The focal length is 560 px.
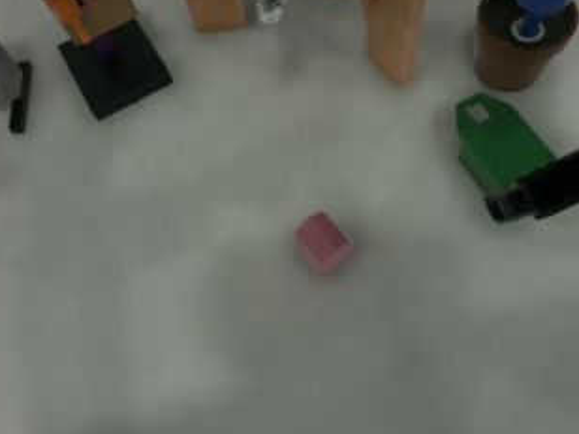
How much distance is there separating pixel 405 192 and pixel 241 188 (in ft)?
0.39

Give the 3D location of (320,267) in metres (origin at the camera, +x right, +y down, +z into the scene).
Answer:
(0.020, 0.033, 0.359)

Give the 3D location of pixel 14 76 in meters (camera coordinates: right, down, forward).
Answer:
(-0.221, -0.113, 0.445)

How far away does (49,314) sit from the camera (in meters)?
0.39

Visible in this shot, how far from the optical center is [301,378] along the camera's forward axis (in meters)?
0.35

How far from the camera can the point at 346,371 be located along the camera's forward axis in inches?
13.89

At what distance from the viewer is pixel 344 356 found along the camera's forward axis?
0.36m

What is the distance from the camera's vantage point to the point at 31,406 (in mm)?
359

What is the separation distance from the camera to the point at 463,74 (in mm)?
444

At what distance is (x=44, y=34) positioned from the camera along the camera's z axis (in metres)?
0.50

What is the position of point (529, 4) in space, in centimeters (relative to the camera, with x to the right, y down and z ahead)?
(15.1, -13.4, 35.8)

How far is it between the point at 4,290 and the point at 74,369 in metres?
0.08

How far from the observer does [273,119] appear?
1.446ft

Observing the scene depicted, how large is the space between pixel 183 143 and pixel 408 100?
0.589 ft

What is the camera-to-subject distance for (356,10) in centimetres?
48.2
